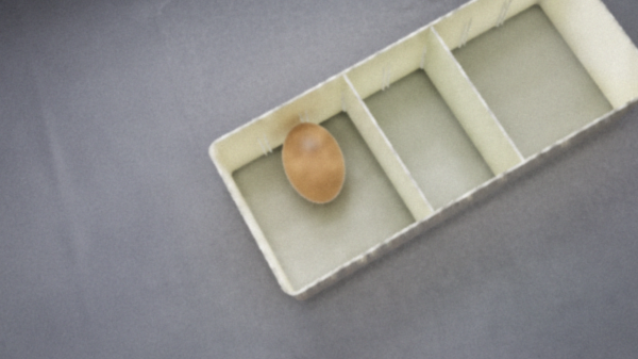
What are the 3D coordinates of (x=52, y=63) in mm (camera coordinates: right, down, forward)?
(-216, -94, 569)

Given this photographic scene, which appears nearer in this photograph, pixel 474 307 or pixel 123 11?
pixel 474 307

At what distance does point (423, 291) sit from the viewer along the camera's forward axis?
50.9 centimetres

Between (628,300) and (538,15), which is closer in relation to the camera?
(628,300)

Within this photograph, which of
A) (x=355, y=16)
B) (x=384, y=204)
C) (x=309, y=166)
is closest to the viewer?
(x=309, y=166)

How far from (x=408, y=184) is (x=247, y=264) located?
137 mm

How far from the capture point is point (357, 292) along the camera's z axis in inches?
20.14

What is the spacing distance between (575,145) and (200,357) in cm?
31.9

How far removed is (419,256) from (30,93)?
1.096 ft

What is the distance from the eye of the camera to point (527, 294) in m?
0.505

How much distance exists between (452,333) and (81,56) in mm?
362

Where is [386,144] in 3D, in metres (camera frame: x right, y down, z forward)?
(0.045, -0.023, 0.468)

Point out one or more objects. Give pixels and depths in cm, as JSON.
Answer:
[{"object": "divider", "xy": [453, 79], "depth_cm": 49.6}]

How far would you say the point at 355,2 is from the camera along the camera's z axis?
56.7 cm

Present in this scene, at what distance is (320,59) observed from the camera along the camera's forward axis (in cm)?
55.7

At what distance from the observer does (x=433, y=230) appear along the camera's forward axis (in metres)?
0.519

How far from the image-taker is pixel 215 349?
0.507 m

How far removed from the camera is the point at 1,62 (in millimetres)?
572
